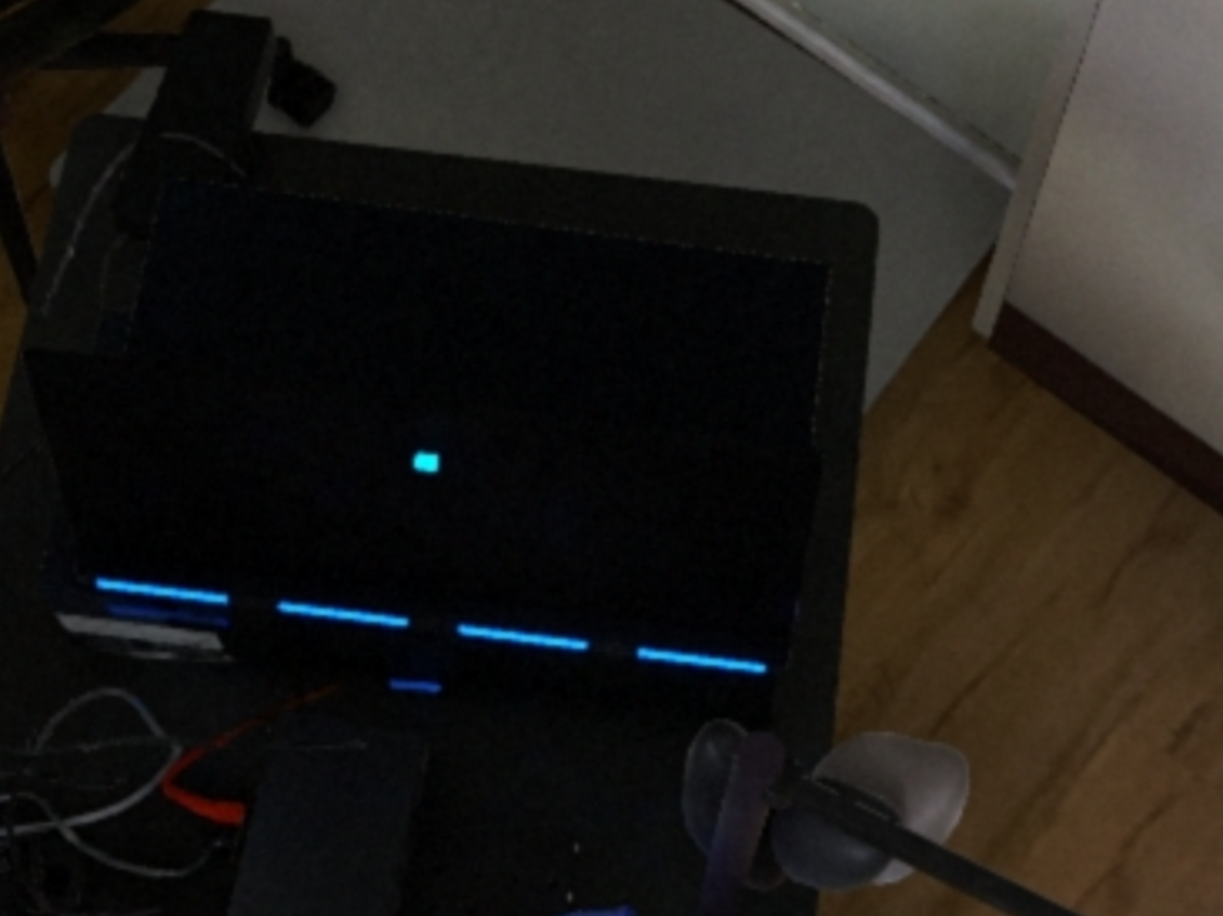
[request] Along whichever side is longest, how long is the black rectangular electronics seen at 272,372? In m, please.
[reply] roughly 0.45 m
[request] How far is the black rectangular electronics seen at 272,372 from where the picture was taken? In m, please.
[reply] roughly 1.60 m
